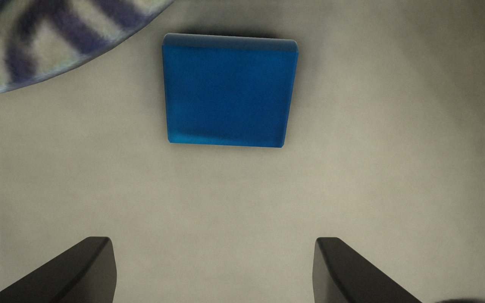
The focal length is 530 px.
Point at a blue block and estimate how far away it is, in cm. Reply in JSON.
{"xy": [205, 103], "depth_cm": 12.1}
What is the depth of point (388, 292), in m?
0.07
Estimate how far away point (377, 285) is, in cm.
7.3
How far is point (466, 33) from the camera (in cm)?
12.6
